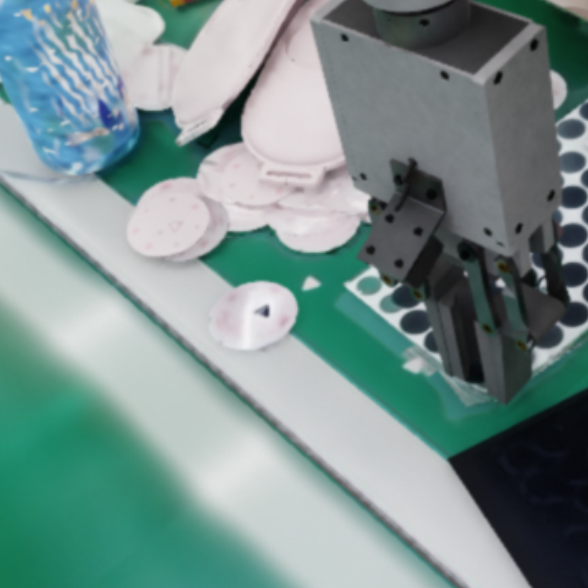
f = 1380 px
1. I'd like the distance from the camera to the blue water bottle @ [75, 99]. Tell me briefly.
It's about 83.5cm away.
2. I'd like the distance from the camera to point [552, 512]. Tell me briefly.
It's about 64.5cm away.
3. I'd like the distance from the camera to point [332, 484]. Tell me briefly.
It's about 69.3cm away.
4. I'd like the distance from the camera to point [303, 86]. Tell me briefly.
It's about 83.4cm away.
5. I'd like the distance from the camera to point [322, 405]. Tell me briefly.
It's about 72.3cm away.
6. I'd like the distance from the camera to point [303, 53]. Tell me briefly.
It's about 85.7cm away.
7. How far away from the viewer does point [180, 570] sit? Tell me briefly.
The camera is 67.9cm from point [180, 570].
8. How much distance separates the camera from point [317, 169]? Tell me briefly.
The depth is 81.6cm.
